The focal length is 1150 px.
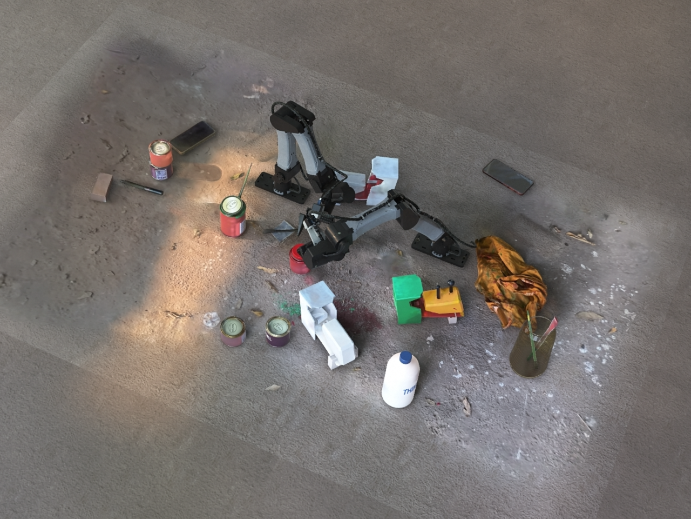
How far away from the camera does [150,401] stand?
3591 mm

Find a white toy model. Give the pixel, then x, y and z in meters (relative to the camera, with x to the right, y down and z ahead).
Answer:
(323, 295), at (-0.072, 0.117, 3.677)

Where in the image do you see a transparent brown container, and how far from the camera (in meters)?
(526, 346), 3.586 meters

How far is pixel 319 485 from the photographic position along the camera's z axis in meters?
3.45

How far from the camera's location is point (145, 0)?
474.6 centimetres

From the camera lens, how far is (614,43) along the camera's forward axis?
15.644 feet

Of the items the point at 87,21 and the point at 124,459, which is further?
the point at 87,21

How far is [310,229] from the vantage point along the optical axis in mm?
3711

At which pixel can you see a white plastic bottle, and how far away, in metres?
[394,395], 3.573 metres

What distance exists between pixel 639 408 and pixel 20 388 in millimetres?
1971

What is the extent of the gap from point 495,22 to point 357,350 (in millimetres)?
1783

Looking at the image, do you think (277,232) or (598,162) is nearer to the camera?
(277,232)

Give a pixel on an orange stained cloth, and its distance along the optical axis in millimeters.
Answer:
[512, 290], 3874 millimeters

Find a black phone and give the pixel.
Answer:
[499, 172]

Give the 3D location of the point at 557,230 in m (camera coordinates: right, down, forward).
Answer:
(0.763, -0.104, 4.124)

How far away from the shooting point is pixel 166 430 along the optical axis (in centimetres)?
353.3

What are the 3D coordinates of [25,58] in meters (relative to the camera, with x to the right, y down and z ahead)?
(-1.255, -0.789, 4.492)

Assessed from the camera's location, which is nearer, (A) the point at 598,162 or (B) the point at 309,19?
(A) the point at 598,162

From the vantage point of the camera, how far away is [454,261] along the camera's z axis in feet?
13.09

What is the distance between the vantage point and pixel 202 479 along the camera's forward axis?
3.44 meters

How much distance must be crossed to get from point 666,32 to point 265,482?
8.752ft

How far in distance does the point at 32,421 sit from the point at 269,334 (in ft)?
2.57
